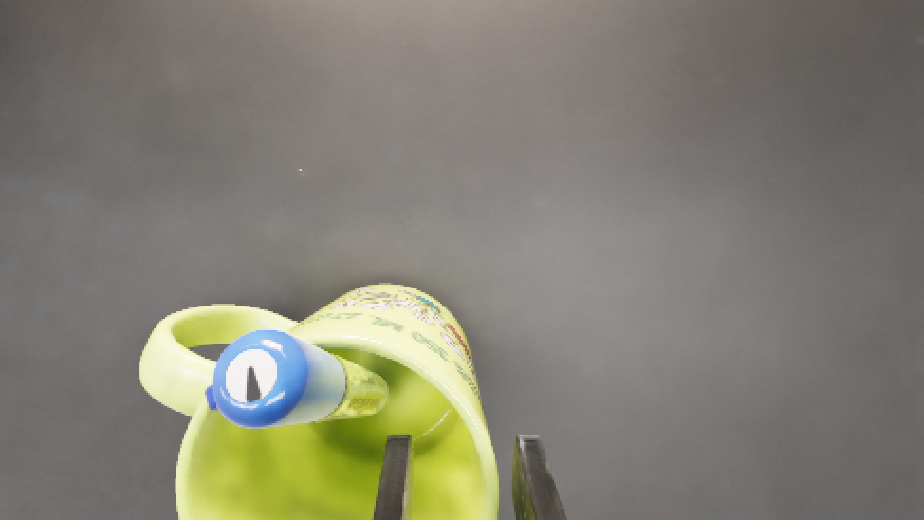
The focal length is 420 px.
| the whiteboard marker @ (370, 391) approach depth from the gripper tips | 0.9 inches |
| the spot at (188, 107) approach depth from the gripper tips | 4.4 inches |
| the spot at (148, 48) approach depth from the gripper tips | 4.7 inches |
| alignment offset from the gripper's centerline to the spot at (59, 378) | Left: 7.7 inches; down: 1.2 inches |
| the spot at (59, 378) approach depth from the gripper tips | 3.1 inches |
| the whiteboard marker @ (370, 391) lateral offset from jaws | Left: 1.2 inches |
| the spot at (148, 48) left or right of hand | Left |
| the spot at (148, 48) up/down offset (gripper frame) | Up: 4.9 inches |
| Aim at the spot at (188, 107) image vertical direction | Up |
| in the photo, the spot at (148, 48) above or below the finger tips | Above |
